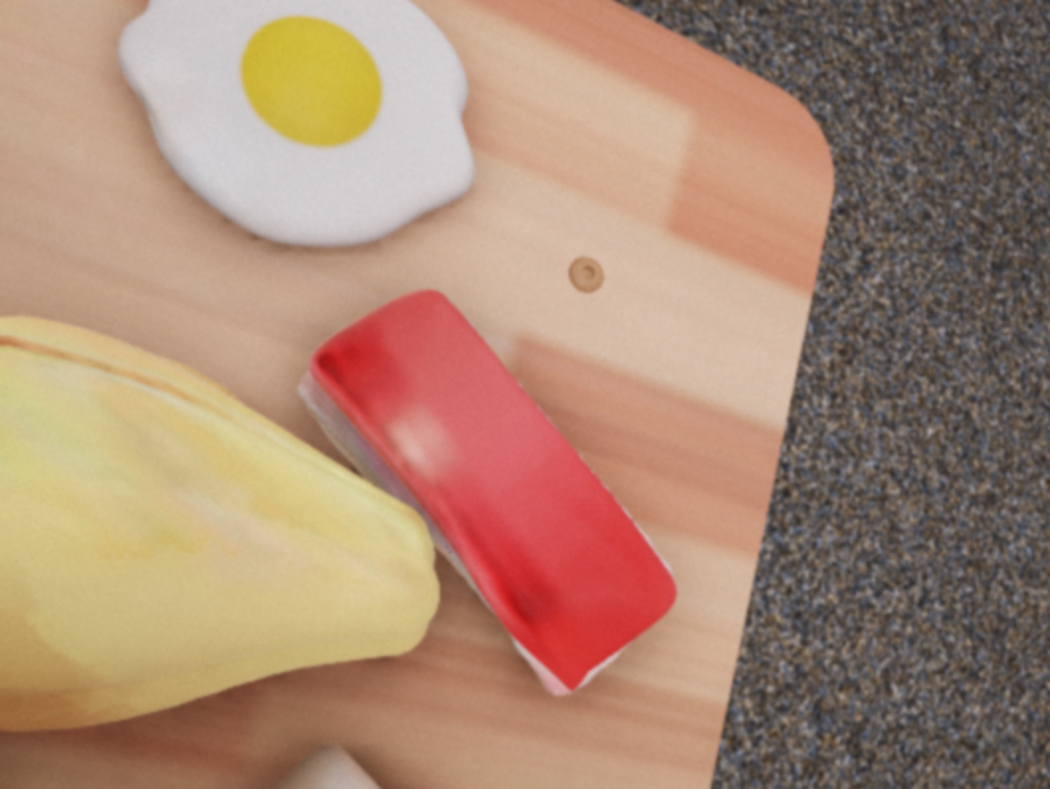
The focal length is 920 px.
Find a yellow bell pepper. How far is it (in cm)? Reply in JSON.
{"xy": [32, 439], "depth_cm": 10.3}
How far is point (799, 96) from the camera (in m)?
0.88
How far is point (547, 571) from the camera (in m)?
0.15
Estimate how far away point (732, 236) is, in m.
0.20
